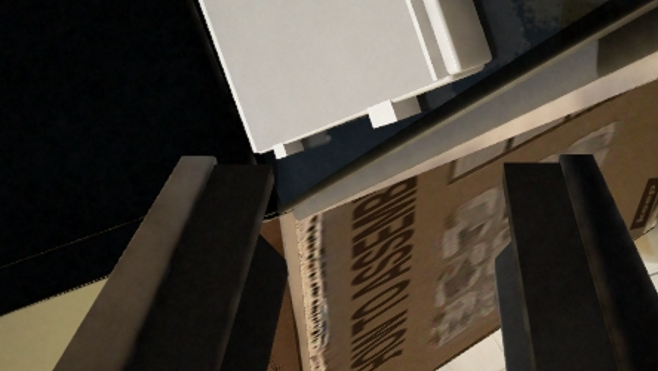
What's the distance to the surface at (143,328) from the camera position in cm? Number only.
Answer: 7.1
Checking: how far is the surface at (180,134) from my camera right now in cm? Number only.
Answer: 31.7
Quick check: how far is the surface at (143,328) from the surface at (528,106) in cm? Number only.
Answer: 9.0
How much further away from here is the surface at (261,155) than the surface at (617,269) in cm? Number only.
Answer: 23.7
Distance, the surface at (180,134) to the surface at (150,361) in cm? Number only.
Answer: 25.6
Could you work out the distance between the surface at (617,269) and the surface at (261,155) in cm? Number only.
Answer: 24.5
